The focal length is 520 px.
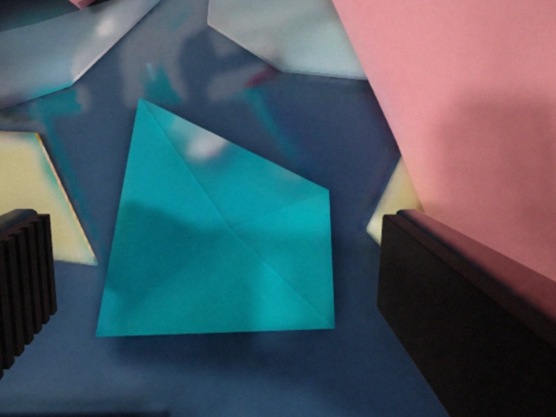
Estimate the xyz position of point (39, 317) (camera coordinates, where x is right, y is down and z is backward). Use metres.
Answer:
(-0.044, 0.020, -0.094)

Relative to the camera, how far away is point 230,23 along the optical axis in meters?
0.148

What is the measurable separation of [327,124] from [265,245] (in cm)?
4.0

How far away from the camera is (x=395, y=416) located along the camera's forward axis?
0.130m

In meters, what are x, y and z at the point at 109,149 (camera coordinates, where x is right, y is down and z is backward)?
(-0.046, -0.016, -0.139)

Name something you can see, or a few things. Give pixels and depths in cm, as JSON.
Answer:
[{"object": "teal paper", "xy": [238, 239], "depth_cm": 12.9}]

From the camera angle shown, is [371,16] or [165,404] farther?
[371,16]

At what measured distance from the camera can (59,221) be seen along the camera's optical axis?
131 millimetres

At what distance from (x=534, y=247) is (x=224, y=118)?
0.291 feet

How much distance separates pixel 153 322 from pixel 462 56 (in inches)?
4.36

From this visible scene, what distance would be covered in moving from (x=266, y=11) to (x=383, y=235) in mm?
80

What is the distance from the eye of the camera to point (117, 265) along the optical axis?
13.0 centimetres

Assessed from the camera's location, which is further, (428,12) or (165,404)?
(428,12)

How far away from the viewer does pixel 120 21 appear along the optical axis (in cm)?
14.5

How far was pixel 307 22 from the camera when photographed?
150mm

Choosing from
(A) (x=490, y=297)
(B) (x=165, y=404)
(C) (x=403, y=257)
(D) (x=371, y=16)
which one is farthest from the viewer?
(D) (x=371, y=16)

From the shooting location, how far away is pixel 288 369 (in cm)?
13.0

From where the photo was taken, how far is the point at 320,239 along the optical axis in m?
0.136
